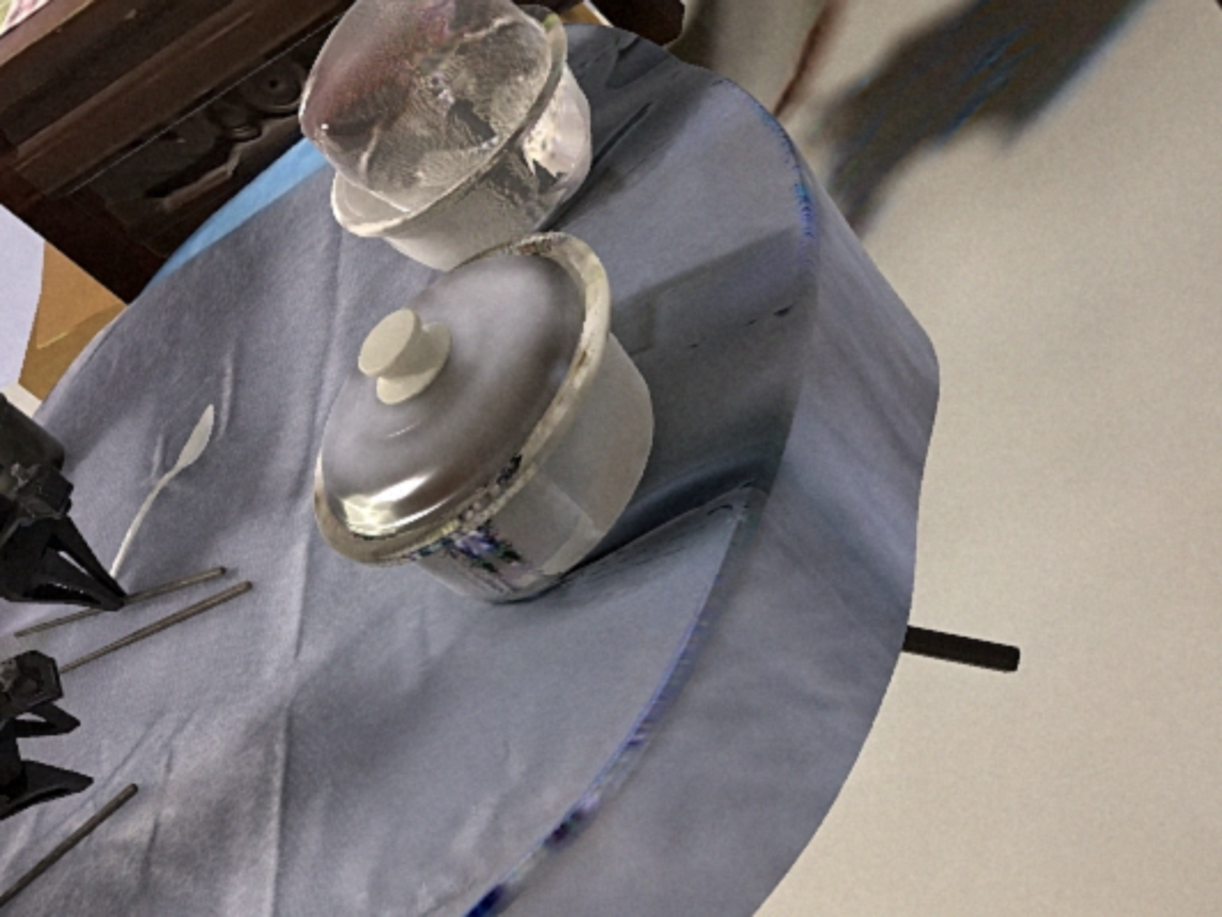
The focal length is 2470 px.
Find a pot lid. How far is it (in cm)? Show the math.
Pixel: (444, 437)
Edges: (333, 516), (557, 263)
Size in the image = √((557 - 333)² + (516 - 263)²) = 338 px
Physical size ≈ 19.5 cm
Distance from the camera = focal length × physical size / size in the image = 2470 × 19.5 / 338 = 142.5 cm
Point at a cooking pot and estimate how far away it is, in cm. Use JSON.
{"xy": [554, 492], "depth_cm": 138.1}
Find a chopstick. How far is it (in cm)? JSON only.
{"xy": [120, 644], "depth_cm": 173.1}
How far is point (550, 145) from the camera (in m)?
1.63
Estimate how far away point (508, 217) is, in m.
1.64
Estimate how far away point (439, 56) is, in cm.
158.8
